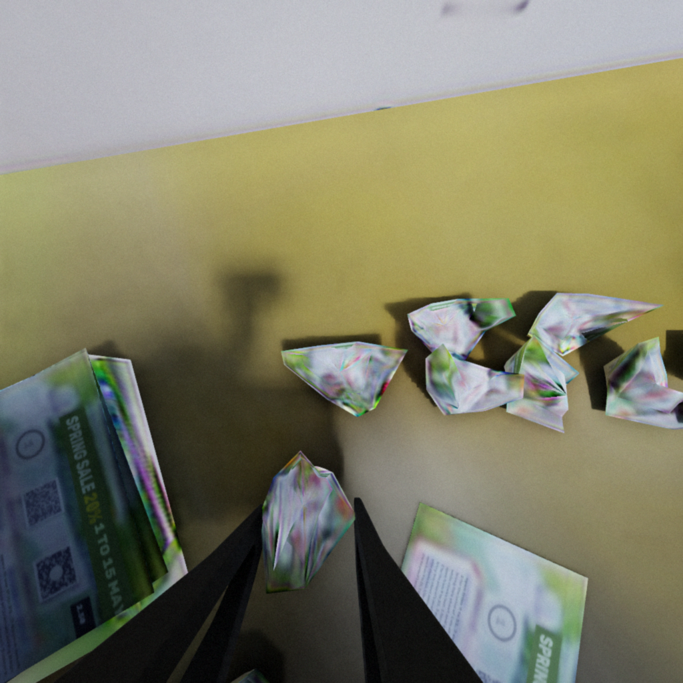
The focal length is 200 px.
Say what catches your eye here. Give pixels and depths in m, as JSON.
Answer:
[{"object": "crumpled paper", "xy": [343, 378], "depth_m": 0.129}]

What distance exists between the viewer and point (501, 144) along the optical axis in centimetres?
18.1

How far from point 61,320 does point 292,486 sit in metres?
0.215

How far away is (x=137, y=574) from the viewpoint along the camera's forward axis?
0.335 ft

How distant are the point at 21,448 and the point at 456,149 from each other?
1.231 feet

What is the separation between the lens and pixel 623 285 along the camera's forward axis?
0.153m

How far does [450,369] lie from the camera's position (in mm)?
110

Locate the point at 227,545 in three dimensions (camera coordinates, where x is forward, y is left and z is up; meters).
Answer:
(0.075, 0.042, -0.076)

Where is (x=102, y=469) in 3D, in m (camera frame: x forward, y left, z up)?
(0.112, 0.133, -0.071)

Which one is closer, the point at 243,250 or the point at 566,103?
the point at 243,250

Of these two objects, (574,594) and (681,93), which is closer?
(574,594)

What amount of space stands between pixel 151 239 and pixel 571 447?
344 mm

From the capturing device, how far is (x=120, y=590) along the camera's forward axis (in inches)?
3.96

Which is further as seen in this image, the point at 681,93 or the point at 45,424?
the point at 681,93

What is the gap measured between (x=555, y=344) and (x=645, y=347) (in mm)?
37

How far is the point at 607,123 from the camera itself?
185mm

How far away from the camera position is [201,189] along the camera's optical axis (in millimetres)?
175

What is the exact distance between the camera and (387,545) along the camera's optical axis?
4.76 inches
